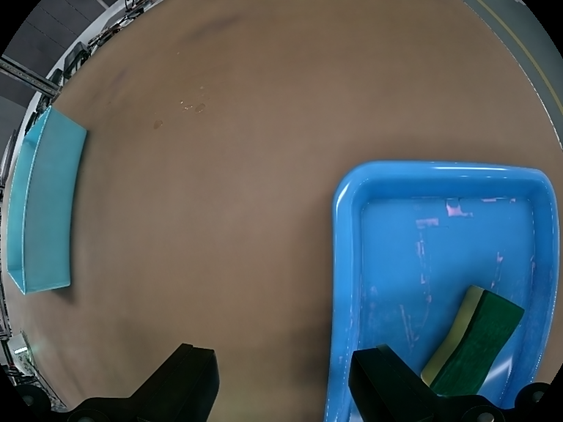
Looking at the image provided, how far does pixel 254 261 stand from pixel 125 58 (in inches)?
19.92

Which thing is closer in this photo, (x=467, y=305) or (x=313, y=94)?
(x=467, y=305)

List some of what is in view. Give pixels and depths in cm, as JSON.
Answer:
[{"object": "light blue box", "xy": [40, 209], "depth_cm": 20.4}]

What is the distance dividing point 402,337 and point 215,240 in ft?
0.642

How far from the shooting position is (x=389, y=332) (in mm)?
155

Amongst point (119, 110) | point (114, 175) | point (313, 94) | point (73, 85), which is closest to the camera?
point (313, 94)

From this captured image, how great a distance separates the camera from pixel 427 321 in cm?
14.9

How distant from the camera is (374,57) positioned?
0.195 metres

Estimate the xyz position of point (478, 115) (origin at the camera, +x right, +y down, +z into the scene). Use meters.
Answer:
(0.221, -0.108, 0.161)

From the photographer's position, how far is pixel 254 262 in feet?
0.630

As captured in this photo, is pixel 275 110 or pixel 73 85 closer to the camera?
pixel 275 110

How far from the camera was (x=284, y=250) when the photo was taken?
18.8 centimetres

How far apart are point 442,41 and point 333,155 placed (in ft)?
0.821

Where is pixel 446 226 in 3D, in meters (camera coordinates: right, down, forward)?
(0.145, 0.014, 0.157)

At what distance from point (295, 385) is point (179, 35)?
0.532m

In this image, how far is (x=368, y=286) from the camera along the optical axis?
0.166 meters

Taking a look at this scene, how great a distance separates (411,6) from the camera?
0.194 meters

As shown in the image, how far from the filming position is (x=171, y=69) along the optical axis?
25.9 centimetres
